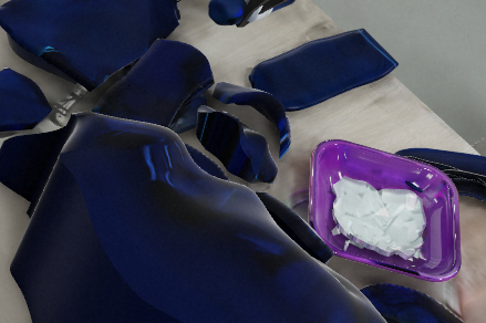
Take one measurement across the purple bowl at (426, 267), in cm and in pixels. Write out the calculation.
True span: about 19.0 cm
Edges: (308, 189), (460, 230)
Span in pixels = sqrt((460 - 308)^2 + (230 - 189)^2) = 157 px
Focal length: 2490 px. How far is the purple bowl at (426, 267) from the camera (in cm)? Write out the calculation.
Distance from the camera = focal length * true span / span in pixels = 2490 * 19.0 / 157 = 301.3 cm
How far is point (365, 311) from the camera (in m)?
2.645
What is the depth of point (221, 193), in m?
2.684
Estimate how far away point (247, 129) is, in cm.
292.5
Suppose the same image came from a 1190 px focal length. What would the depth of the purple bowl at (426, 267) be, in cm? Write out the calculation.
Distance from the camera = focal length * true span / span in pixels = 1190 * 19.0 / 157 = 144.0 cm
